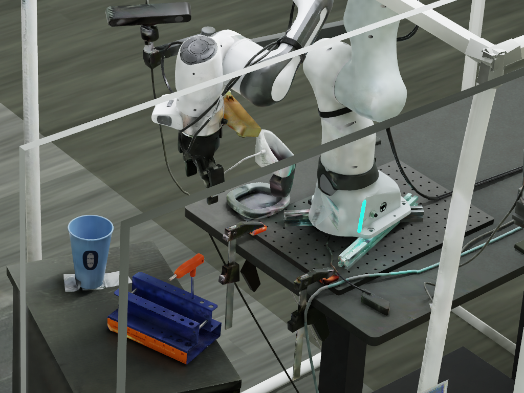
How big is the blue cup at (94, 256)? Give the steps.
Actual size ≈ 14.7 cm
Edges: (88, 214), (99, 286)
Apparent size = √((99 - 88)² + (286 - 214)²) = 73 px
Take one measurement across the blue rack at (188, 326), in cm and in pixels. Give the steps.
Actual size ≈ 13.4 cm
Edges: (156, 351), (183, 289)
Apparent size = √((183 - 156)² + (351 - 289)²) = 68 px
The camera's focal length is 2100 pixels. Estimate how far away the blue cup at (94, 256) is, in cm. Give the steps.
Distance = focal length × actual size / apparent size = 2100 × 14.7 / 73 = 422.9 cm
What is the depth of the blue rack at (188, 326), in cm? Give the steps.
Distance = focal length × actual size / apparent size = 2100 × 13.4 / 68 = 413.8 cm
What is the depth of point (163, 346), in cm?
406.3
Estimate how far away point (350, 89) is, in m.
4.183
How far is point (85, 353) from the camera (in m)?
4.062
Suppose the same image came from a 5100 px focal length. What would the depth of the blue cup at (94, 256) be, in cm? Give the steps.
Distance = focal length × actual size / apparent size = 5100 × 14.7 / 73 = 1027.0 cm
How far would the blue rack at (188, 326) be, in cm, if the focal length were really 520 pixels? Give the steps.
Distance = focal length × actual size / apparent size = 520 × 13.4 / 68 = 102.5 cm
